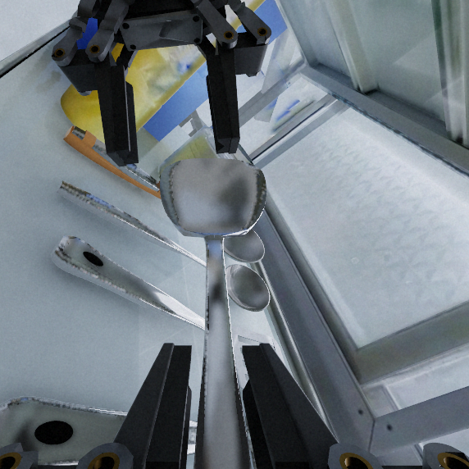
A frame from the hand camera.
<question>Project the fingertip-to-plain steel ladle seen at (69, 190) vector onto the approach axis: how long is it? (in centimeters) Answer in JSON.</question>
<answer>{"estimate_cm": 11}</answer>
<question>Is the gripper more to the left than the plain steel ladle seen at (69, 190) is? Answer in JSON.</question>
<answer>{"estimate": false}</answer>
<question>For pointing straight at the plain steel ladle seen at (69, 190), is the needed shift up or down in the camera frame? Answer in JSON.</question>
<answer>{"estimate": "up"}</answer>
